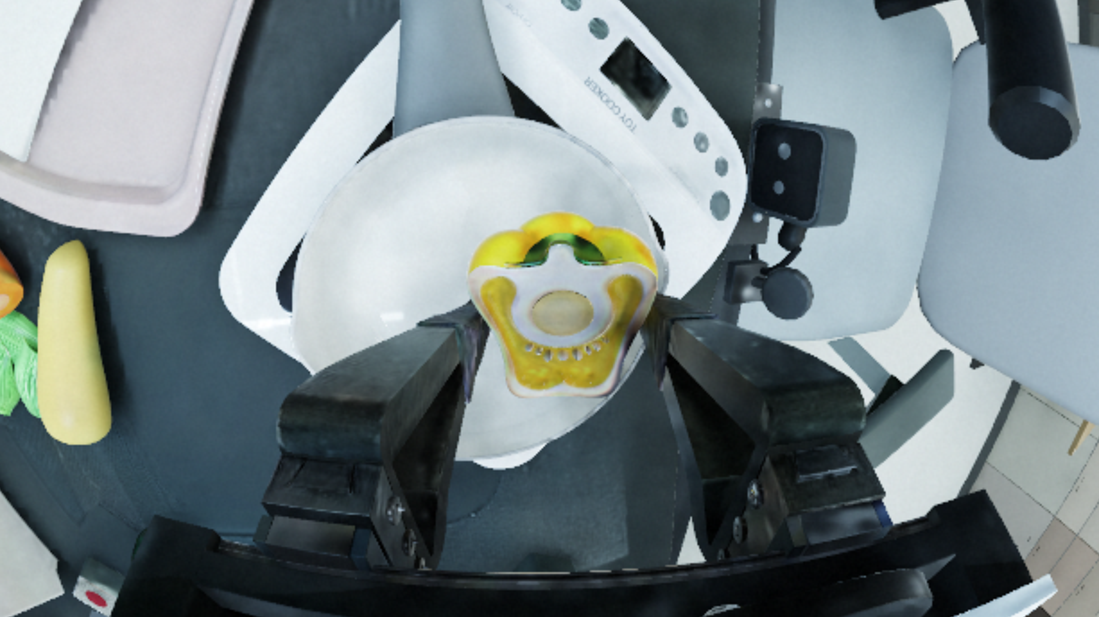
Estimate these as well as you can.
(1) How much jaw opening does the yellow pepper located at (590, 311) require?
[A] 9.1 centimeters [B] 4.6 centimeters
Solution: [B] 4.6 centimeters
(2) Pick the farther one: the knife block located at (52, 558) or the yellow pepper located at (590, 311).
[A] the knife block [B] the yellow pepper
Solution: [A] the knife block
(3) From the camera, how far is the knife located at (13, 133)?
[A] 11.5 centimeters [B] 2.4 centimeters [C] 5.2 centimeters
Solution: [A] 11.5 centimeters
(4) Give an estimate of the distance between the yellow pepper located at (590, 311) and the knife block located at (52, 558).
[A] 73.7 centimeters [B] 41.0 centimeters
Solution: [B] 41.0 centimeters
